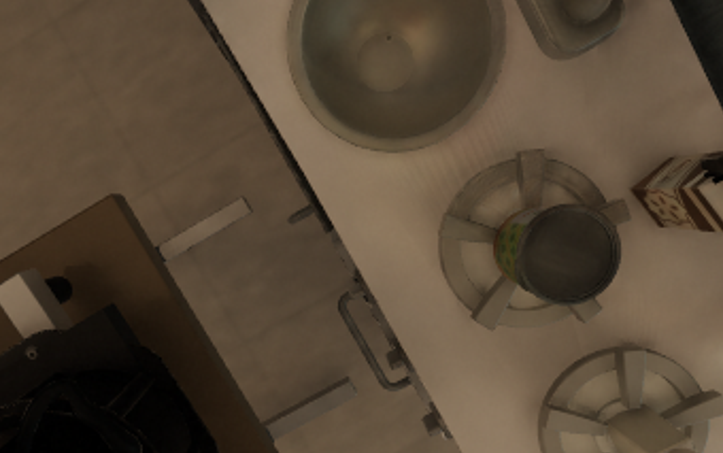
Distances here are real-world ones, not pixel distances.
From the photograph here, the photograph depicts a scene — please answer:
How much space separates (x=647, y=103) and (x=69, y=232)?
0.423 m

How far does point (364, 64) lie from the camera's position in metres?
0.481

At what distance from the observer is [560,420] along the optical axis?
0.428 m

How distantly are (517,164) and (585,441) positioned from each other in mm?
231

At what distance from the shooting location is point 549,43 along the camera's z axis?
42.5 centimetres

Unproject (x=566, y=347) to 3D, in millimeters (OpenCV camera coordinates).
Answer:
(161, 98, 450)

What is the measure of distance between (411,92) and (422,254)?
0.143 meters

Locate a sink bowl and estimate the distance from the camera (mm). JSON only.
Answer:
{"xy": [385, 1], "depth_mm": 469}

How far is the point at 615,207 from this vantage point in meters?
0.422

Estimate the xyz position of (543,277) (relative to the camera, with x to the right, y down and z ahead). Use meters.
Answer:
(0.115, 0.034, 0.366)

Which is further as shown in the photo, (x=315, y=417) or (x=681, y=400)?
(x=315, y=417)

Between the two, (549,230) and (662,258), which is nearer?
(549,230)

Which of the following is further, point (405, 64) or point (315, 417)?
point (315, 417)

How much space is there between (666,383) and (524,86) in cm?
26.1

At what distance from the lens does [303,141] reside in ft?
1.388

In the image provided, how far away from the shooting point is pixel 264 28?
1.366ft

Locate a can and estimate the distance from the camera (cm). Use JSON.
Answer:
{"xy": [530, 243], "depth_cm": 36.4}

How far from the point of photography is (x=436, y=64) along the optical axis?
0.478 meters

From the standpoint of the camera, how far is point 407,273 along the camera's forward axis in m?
0.435
